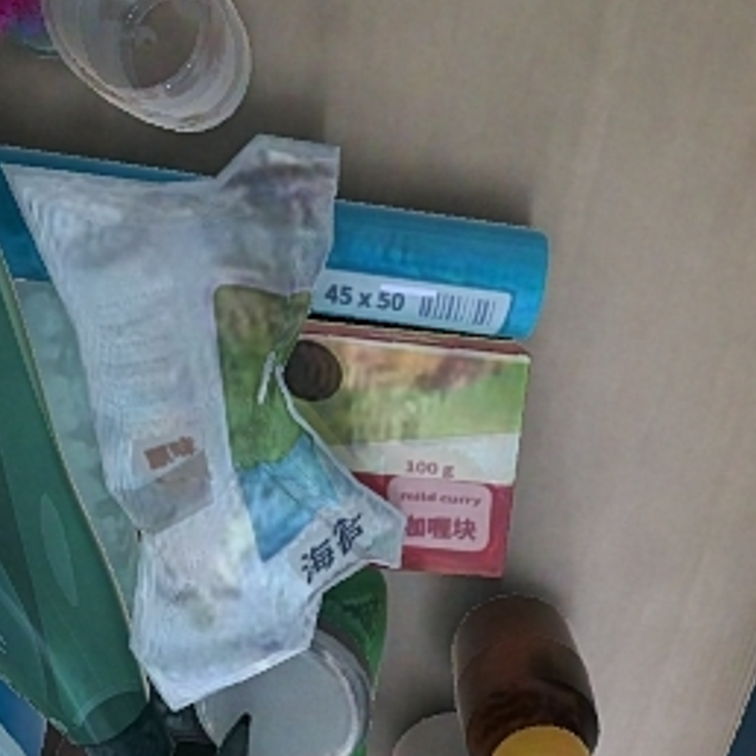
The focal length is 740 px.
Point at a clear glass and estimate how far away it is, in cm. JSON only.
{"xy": [121, 7], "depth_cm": 26.0}
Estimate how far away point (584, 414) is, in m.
0.333
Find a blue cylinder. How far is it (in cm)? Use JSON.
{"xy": [364, 276], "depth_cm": 26.6}
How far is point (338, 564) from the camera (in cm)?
27.9
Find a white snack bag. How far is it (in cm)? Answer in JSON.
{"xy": [250, 262], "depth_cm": 25.1}
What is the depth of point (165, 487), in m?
0.264
